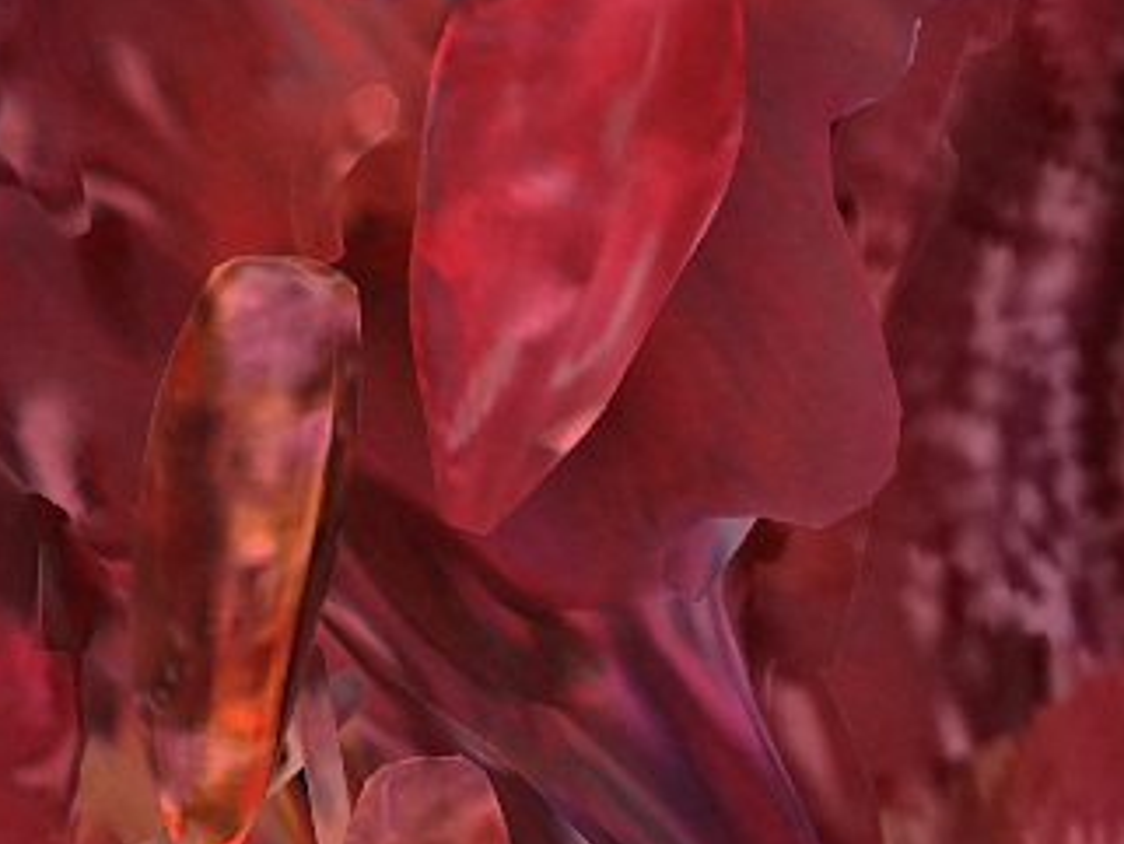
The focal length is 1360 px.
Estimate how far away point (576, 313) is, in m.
0.124
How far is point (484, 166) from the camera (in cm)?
11.9
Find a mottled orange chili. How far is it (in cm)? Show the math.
Position in the image: (229, 523)
Opposite edges: (133, 554), (332, 582)
Apparent span = √((332 - 133)² + (582 - 554)²) = 201 px
Physical span ≈ 2.3 cm
Distance from the camera = focal length · physical span / apparent span = 1360 · 2.3 / 201 = 15.6 cm
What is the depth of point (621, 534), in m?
0.145
